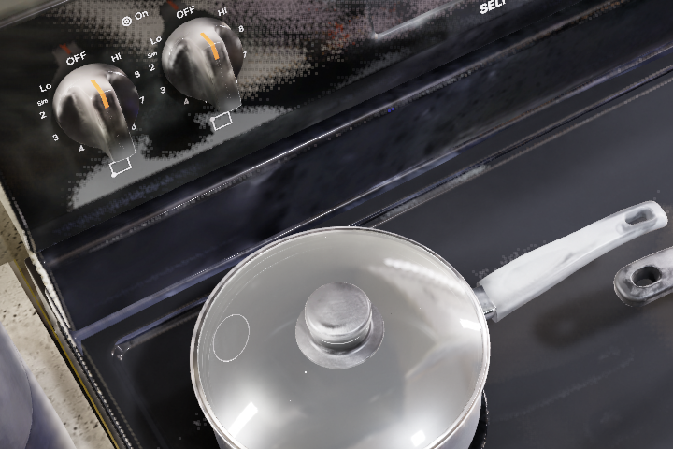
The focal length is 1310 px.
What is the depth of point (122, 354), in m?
0.96
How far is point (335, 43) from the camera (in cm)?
89.0
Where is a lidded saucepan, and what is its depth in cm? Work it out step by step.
Location: (298, 366)
Opposite edges: (193, 354), (487, 354)
Span in the image = 487 − 193 = 294 px
Real span ≈ 19.0 cm
Depth = focal length × real span ÷ span in the image = 1310 × 19.0 ÷ 294 = 84.7 cm
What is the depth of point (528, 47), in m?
1.03
